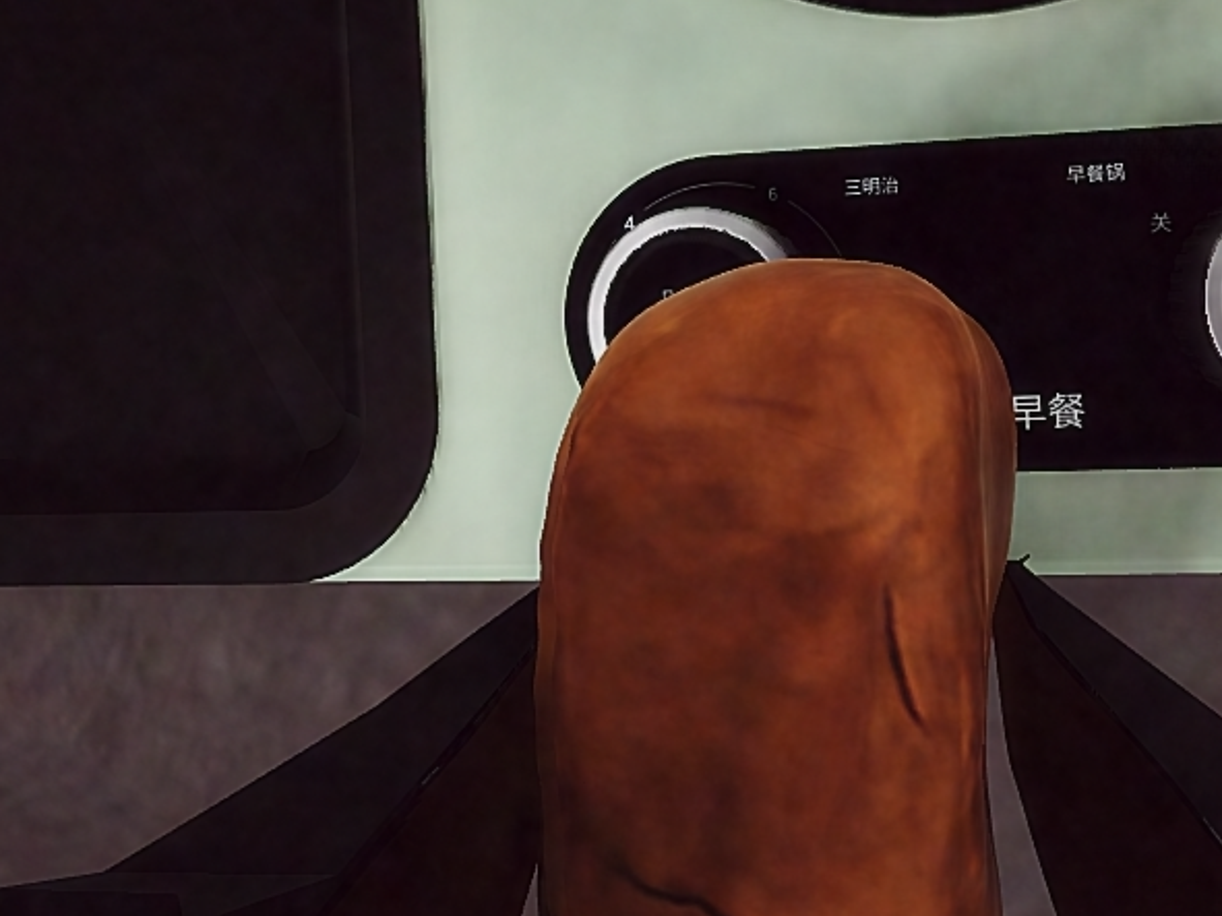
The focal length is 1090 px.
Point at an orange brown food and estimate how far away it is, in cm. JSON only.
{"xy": [830, 426], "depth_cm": 9.9}
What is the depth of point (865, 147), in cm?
17.0
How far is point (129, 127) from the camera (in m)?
0.196
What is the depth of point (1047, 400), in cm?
16.7
